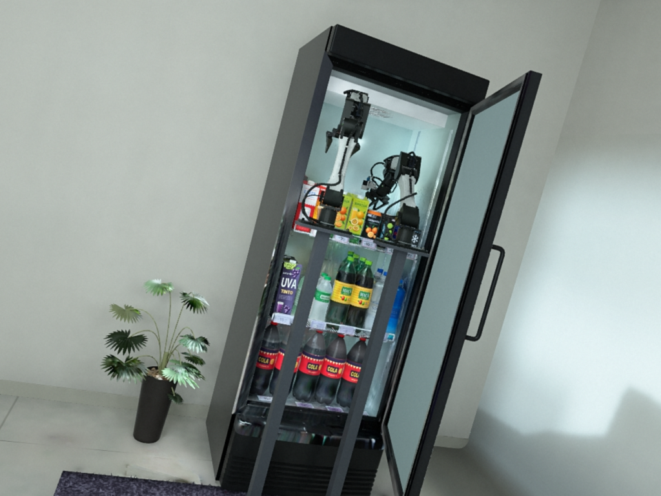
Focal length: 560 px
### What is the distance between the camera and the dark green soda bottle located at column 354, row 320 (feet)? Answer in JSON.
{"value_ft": 8.1}

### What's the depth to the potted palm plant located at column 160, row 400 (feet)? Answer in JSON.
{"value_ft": 8.3}

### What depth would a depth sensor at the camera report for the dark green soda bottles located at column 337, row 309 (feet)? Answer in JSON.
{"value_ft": 8.0}

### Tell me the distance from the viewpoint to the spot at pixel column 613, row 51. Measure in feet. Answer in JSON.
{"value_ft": 9.9}

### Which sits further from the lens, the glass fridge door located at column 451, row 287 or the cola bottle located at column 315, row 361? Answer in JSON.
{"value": "cola bottle"}

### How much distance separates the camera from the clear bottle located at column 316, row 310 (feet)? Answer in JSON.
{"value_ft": 7.9}

